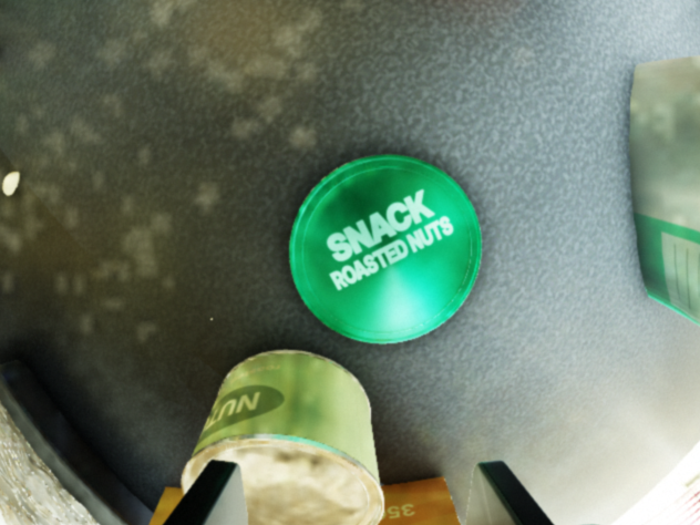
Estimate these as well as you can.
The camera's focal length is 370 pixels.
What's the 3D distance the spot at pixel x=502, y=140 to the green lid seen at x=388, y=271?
8.1 centimeters.

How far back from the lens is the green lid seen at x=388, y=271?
16.2 centimeters.

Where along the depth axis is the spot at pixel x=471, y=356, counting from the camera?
18.3 centimeters.

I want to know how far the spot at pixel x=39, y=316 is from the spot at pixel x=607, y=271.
33.7 centimeters.

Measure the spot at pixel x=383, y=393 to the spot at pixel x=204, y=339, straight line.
9.7 centimeters.

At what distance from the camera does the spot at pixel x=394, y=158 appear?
14.8 centimeters.

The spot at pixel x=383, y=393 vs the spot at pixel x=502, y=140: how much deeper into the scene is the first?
3.3 centimeters.

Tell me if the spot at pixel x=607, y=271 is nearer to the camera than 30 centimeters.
Yes.

